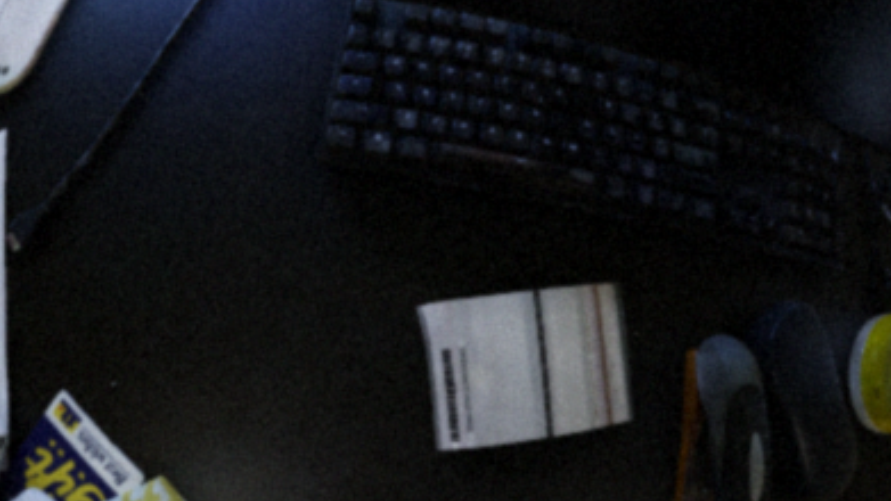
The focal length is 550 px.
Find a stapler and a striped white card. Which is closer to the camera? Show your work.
Stapler: at (737, 447), depth ≈ 28.8 cm
Striped white card: at (495, 365), depth ≈ 36.0 cm
Depths: 28.8 < 36.0
Answer: stapler
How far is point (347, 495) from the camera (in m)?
0.354
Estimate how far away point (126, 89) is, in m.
0.396
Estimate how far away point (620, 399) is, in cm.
36.3
